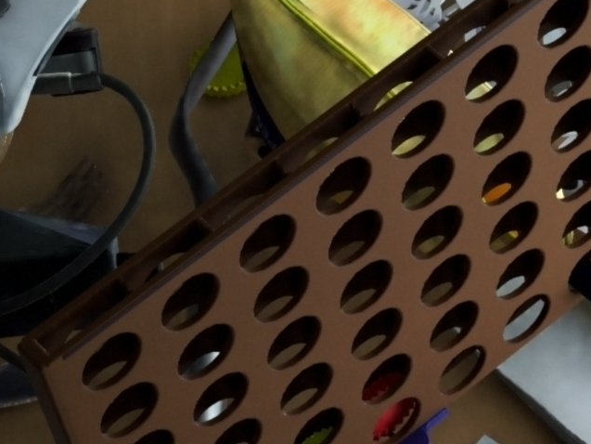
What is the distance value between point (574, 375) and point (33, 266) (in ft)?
0.769

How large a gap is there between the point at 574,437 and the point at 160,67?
291 millimetres

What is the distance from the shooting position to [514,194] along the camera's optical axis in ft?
3.587

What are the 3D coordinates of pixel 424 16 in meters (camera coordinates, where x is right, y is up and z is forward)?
(0.058, 0.093, 1.299)

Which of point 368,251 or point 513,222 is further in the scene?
point 513,222

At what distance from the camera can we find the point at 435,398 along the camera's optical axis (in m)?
1.148

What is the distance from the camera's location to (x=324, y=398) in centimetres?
109.1

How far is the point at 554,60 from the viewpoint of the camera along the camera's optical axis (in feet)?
3.459

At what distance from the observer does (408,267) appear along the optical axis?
3.523ft

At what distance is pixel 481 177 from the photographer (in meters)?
1.070

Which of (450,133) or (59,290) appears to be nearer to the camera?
(450,133)

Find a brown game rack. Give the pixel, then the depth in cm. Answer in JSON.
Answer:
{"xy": [301, 267], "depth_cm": 104.7}

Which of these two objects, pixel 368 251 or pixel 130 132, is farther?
pixel 130 132

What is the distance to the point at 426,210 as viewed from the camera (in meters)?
1.058

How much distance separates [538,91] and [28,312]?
0.240 meters

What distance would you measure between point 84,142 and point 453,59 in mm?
357

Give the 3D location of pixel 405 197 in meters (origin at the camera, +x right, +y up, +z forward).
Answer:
(0.041, 0.009, 1.067)

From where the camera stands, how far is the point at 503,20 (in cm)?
101.7
